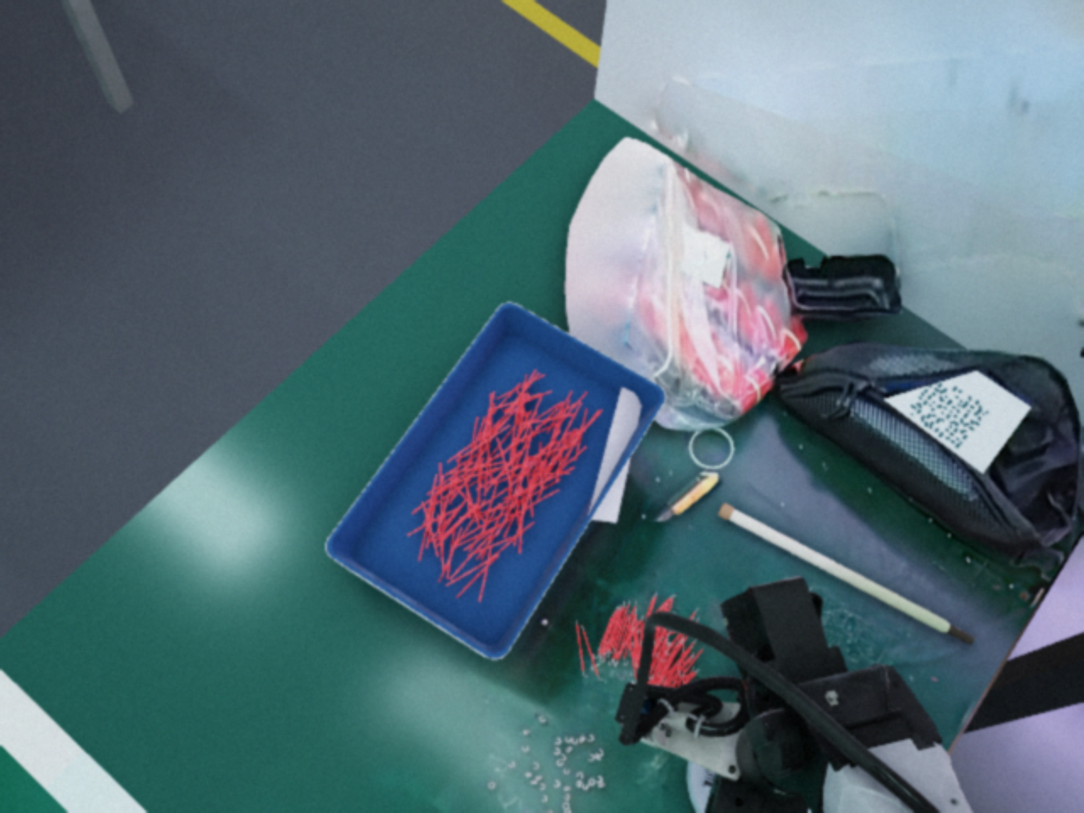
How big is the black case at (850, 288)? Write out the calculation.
Real span ≈ 11.0 cm
Edge pixels: (787, 292), (900, 286)
Apparent span = √((900 - 787)² + (292 - 286)²) = 113 px
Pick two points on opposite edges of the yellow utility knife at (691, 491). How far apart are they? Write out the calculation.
Real span ≈ 7.3 cm
Edge pixels: (656, 521), (715, 472)
Apparent span = √((715 - 656)² + (521 - 472)²) = 77 px
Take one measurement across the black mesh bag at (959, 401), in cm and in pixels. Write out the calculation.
Real span ≈ 15.1 cm
Edge pixels: (898, 489), (996, 350)
Apparent span = √((996 - 898)² + (489 - 350)²) = 170 px
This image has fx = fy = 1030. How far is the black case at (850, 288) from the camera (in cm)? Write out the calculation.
Distance = focal length × real span / apparent span = 1030 × 11.0 / 113 = 100.3 cm
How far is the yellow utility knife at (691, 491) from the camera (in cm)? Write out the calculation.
Distance = focal length × real span / apparent span = 1030 × 7.3 / 77 = 97.6 cm
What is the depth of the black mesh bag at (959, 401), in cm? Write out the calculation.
Distance = focal length × real span / apparent span = 1030 × 15.1 / 170 = 91.5 cm
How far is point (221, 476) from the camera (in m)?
0.91
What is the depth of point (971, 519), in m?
0.90
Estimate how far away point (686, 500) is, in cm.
92.5
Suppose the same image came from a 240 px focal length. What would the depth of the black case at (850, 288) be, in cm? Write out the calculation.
Distance = focal length × real span / apparent span = 240 × 11.0 / 113 = 23.4 cm
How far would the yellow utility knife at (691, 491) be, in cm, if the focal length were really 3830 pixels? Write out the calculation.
Distance = focal length × real span / apparent span = 3830 × 7.3 / 77 = 363.1 cm
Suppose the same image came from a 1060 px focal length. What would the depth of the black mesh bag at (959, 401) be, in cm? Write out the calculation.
Distance = focal length × real span / apparent span = 1060 × 15.1 / 170 = 94.2 cm
